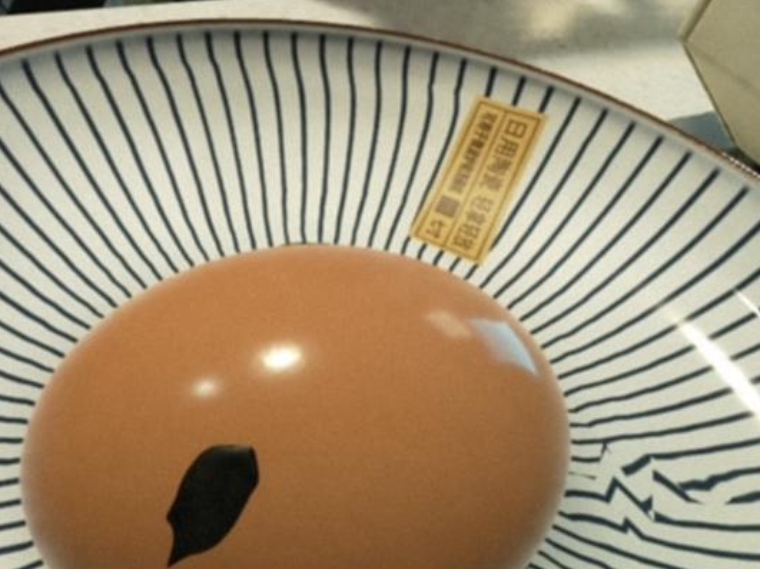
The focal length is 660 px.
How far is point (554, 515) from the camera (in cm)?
6.4
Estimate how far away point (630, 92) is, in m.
0.197
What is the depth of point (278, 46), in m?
0.138
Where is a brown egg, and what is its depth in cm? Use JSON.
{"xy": [341, 522], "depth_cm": 5.0}
